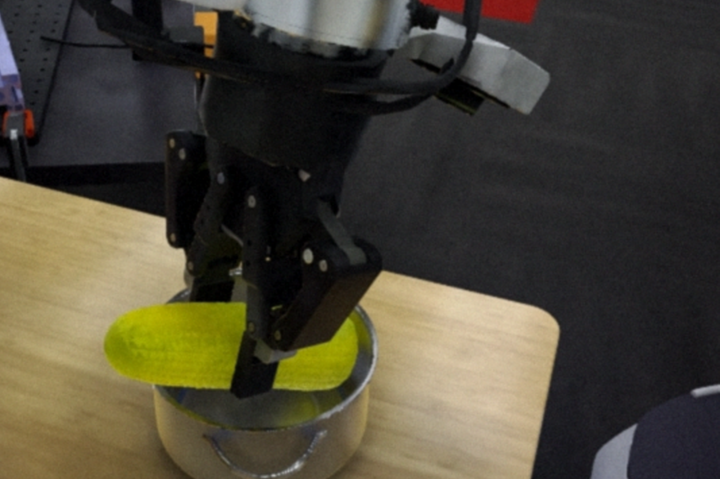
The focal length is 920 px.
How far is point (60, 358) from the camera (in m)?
0.542
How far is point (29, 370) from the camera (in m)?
0.533
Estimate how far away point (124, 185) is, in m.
2.150
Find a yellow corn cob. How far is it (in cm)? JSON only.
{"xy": [145, 339], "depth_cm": 40.5}
